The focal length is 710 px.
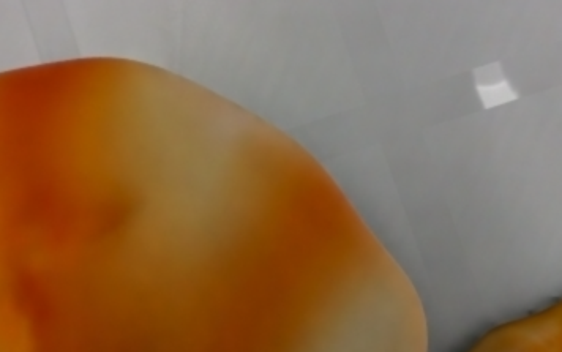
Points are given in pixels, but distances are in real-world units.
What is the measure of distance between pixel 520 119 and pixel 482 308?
56 mm

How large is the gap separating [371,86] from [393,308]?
0.122 metres

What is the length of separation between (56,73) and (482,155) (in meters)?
0.145

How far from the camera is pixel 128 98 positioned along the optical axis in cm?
9.5

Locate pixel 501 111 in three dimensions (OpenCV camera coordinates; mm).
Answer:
(63, -18, 211)

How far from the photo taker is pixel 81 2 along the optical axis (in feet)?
0.703

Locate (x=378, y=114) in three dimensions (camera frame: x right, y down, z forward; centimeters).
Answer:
(2.8, -1.8, 21.1)

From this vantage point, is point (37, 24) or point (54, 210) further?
point (37, 24)

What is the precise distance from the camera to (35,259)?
0.083 m

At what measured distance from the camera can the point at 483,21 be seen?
0.213 m

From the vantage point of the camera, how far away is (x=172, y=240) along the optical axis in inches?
3.56

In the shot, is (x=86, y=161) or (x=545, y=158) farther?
(x=545, y=158)

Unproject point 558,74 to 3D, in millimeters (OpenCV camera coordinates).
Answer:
(79, -29, 212)

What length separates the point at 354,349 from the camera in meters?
0.092

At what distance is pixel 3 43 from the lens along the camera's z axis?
21.3cm

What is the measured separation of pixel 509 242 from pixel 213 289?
14.1 cm

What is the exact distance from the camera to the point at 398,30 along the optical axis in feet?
0.700

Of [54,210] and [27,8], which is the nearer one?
[54,210]

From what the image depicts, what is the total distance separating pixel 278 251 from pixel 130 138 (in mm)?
24

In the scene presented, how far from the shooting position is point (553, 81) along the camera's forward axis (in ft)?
0.695
